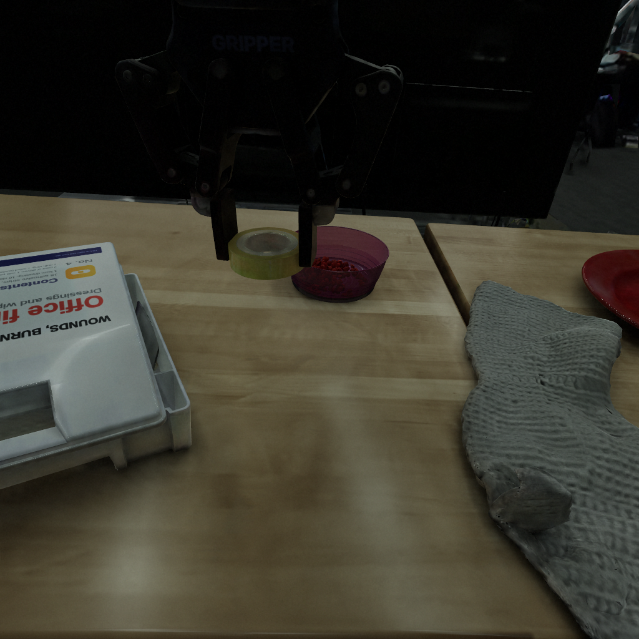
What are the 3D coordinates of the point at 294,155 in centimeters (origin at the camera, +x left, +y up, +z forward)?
(1.2, 7.9, 22.6)

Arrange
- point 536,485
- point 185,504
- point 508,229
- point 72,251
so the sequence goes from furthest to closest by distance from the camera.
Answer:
point 508,229 → point 72,251 → point 185,504 → point 536,485

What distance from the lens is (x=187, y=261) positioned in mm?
570

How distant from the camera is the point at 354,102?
213 mm

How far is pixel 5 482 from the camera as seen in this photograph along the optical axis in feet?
0.912

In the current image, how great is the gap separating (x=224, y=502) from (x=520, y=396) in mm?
248

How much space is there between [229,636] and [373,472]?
5.26 inches

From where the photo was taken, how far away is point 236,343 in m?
0.441

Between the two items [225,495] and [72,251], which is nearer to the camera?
[225,495]

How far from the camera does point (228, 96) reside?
0.216m

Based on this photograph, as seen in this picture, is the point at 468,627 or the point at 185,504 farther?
the point at 185,504

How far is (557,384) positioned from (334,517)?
0.223 meters

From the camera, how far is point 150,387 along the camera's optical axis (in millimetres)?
303

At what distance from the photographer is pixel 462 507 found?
310 mm

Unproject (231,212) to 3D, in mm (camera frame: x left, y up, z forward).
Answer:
(51, 62, 271)

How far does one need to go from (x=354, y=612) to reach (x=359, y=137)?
245mm

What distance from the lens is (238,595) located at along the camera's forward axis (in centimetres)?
25.4

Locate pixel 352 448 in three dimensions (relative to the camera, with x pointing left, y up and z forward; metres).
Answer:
(-0.024, -0.095, 0.344)

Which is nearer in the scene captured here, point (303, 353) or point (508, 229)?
point (303, 353)

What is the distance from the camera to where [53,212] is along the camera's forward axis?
0.667 m

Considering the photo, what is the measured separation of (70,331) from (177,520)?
146 mm

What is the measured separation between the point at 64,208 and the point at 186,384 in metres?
0.445

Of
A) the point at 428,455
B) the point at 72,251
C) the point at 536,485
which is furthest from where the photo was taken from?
the point at 72,251
